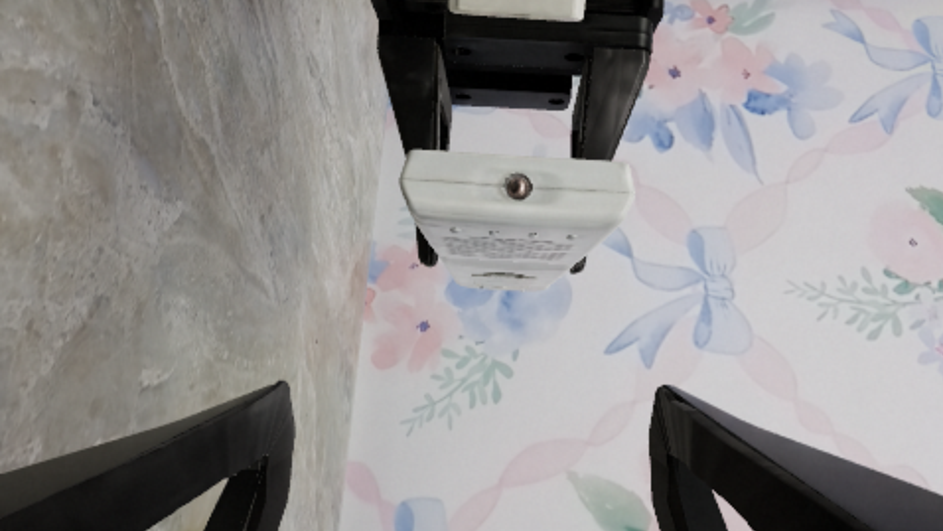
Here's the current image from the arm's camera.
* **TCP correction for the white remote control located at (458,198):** 0.1 inches left, then 1.7 inches up
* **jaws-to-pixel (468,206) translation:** 0.0 inches left, then 1.6 inches up, then 0.6 inches forward
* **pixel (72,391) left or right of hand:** Left
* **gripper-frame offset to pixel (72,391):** 6.0 inches left, then 2.0 inches down, then 3.5 inches forward
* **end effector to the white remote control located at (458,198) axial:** 0.6 inches
